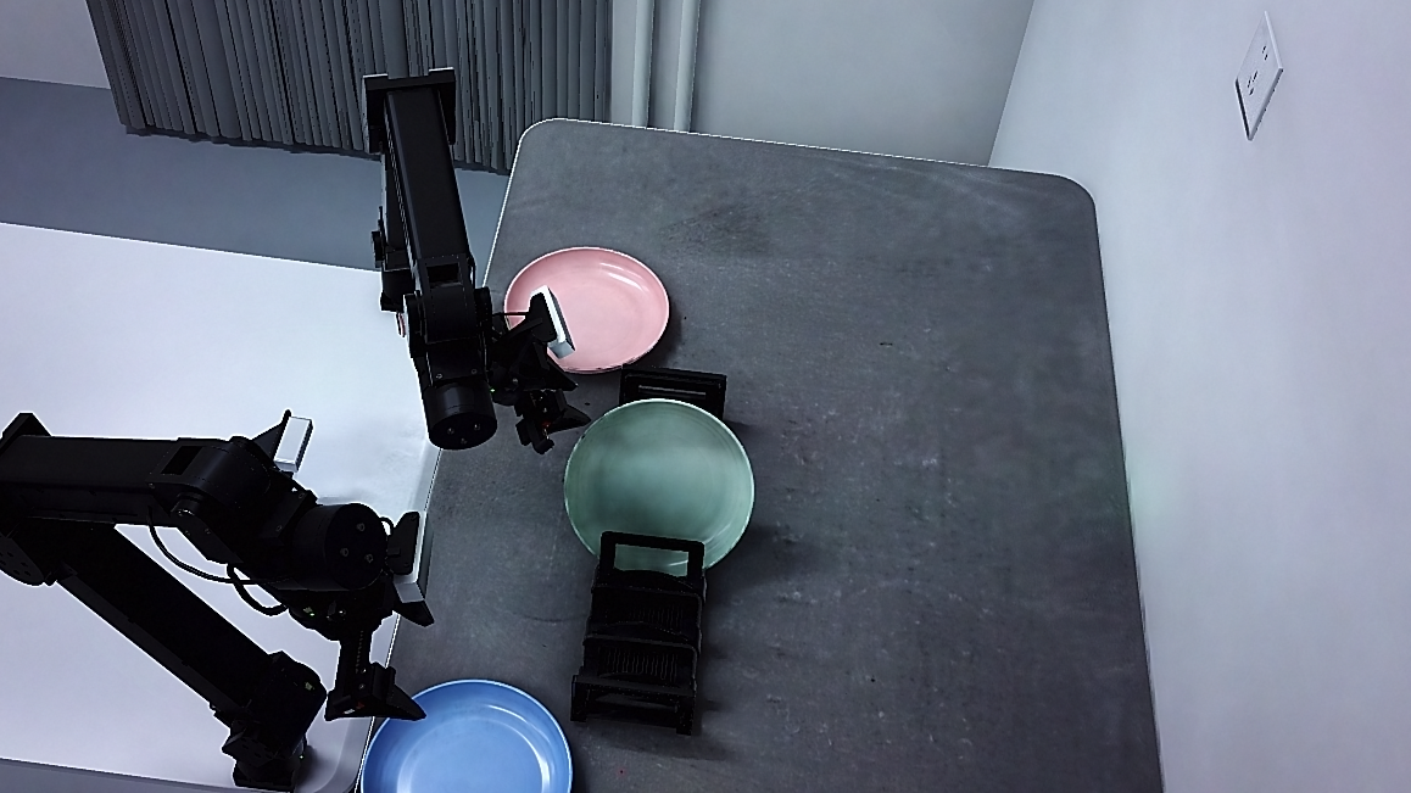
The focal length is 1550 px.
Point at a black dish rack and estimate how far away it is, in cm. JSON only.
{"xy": [634, 612], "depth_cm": 160.0}
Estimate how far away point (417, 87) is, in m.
1.46
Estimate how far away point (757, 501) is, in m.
1.71
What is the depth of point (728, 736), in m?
1.52
